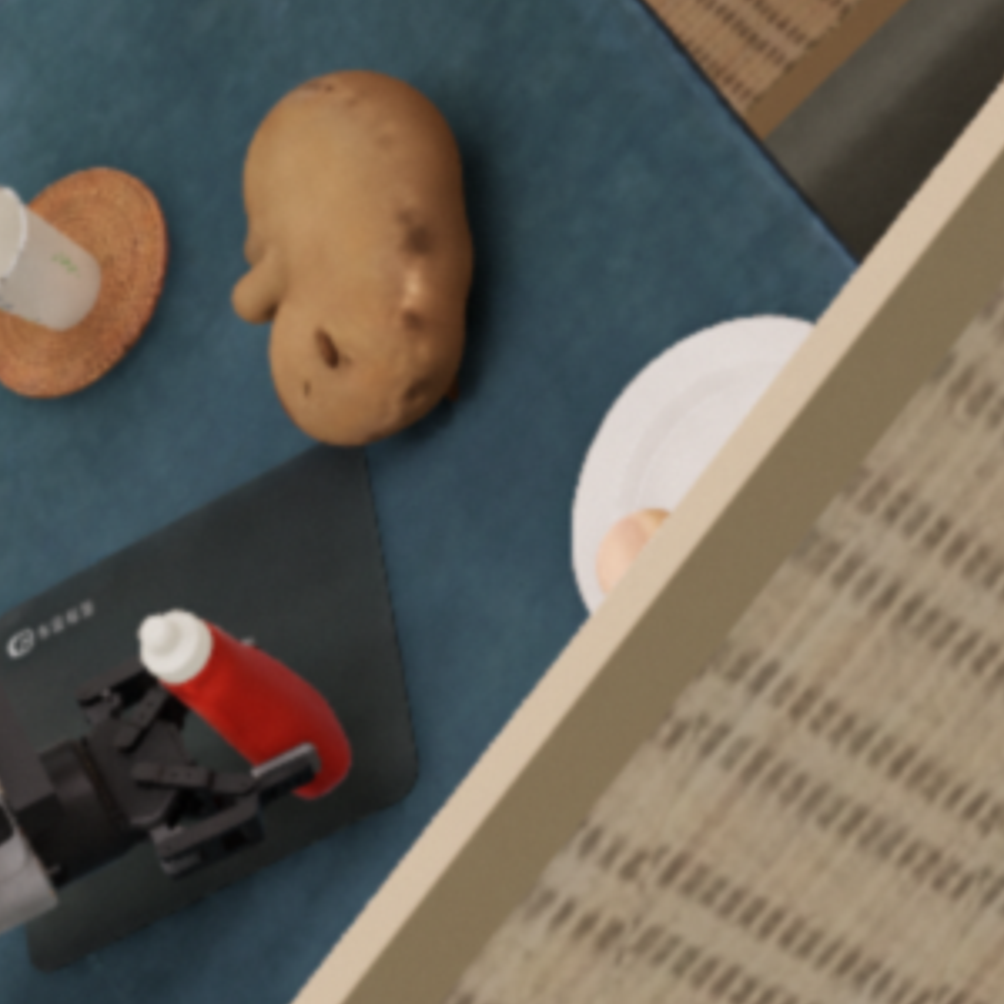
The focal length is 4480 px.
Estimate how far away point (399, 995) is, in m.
1.27
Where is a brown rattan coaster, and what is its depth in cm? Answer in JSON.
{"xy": [118, 319], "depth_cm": 281.6}
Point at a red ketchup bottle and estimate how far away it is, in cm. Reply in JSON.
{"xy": [272, 721], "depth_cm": 246.9}
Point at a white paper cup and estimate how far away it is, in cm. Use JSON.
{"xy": [38, 276], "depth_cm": 279.1}
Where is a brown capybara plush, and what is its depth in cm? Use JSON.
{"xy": [316, 185], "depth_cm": 259.3}
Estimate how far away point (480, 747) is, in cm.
253.2
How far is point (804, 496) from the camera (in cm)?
124.0
